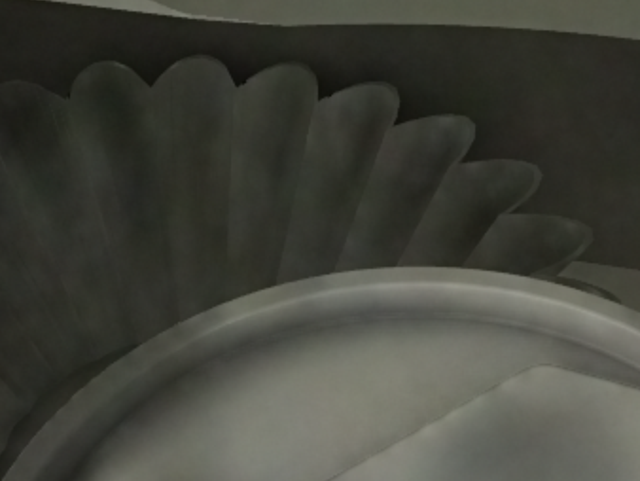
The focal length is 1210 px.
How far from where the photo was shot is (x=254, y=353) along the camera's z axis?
125 millimetres

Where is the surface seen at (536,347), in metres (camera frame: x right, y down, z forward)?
(0.022, 0.011, 0.124)

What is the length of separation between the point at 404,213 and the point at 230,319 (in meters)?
0.232

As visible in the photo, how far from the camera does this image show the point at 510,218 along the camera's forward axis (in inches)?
12.42

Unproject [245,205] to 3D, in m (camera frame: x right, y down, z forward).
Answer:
(-0.022, -0.010, 0.370)

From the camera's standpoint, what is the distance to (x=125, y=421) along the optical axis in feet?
0.387

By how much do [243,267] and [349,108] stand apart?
0.057 m

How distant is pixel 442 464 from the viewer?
0.109 meters

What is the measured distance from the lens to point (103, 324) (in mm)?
366

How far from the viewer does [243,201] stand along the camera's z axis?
1.213ft

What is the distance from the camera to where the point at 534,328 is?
12.5 cm

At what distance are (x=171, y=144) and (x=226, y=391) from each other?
0.258 m

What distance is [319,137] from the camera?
0.361m

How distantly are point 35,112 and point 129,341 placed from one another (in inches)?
2.89

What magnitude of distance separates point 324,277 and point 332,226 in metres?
0.235

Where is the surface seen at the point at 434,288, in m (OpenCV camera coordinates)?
(0.012, 0.005, 0.126)

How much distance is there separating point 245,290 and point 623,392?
259 mm

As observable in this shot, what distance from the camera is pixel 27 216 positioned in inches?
14.14
